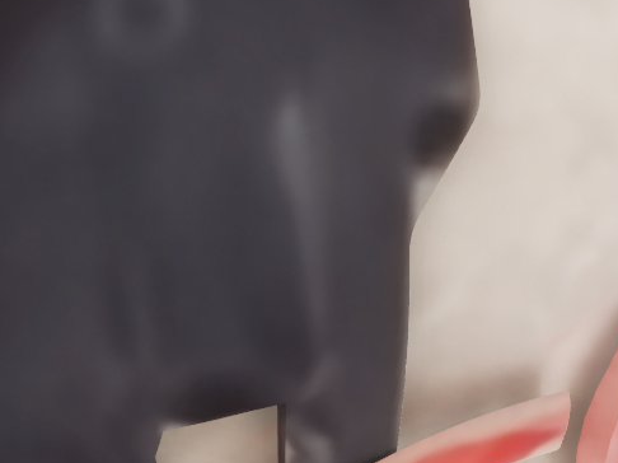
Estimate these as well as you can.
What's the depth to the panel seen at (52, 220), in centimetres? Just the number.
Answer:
7.8
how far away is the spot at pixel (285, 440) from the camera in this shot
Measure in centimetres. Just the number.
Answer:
9.7
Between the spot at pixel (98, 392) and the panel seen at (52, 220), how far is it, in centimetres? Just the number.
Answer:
2.8
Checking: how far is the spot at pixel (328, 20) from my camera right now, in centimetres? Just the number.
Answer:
8.0
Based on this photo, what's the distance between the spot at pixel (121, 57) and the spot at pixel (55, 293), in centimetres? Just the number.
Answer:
3.4
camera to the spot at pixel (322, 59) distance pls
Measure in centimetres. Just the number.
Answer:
8.1
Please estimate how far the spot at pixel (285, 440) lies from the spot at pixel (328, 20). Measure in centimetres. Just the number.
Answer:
6.5
